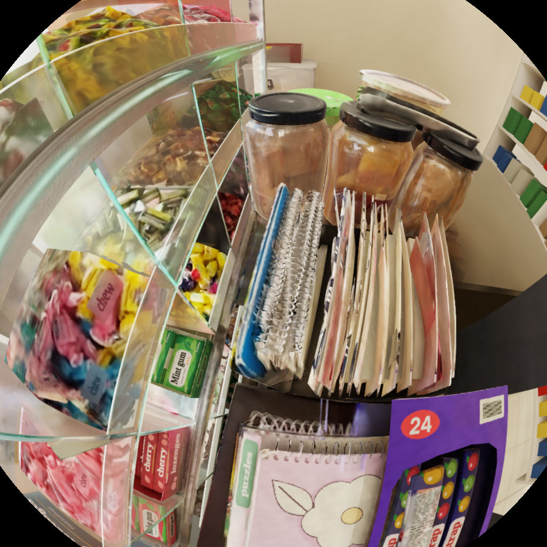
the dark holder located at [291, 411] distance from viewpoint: 18.9 centimeters.
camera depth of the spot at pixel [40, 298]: 12.4 centimeters.
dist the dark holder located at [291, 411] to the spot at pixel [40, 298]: 25.0 centimeters.
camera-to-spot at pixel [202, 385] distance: 29.2 centimeters.
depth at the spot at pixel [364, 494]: 11.8 centimeters.
